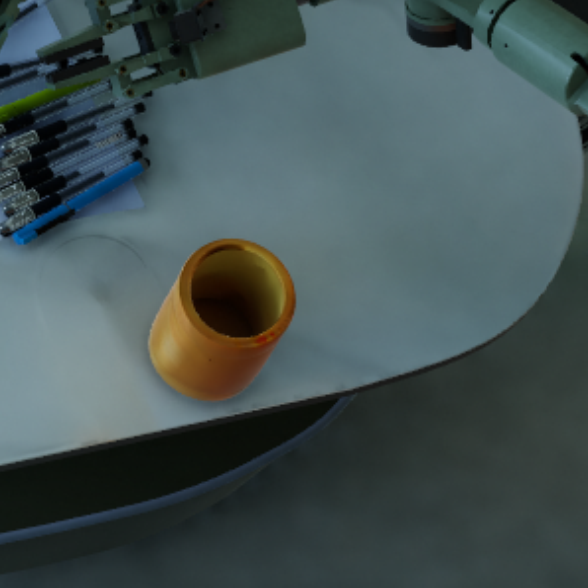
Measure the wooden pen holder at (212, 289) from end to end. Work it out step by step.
Physical size ≈ 14.0 cm
Edge pixels: (181, 394), (263, 246)
Apparent size = √((263 - 181)² + (394 - 246)²) = 169 px
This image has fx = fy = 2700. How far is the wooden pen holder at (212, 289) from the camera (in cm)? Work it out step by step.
Depth = focal length · physical size / apparent size = 2700 · 14.0 / 169 = 223.7 cm
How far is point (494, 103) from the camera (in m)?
2.39
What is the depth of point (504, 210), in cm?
232.9
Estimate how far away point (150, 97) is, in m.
2.33
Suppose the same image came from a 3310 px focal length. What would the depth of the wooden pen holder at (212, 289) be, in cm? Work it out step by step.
Depth = focal length · physical size / apparent size = 3310 · 14.0 / 169 = 274.2 cm
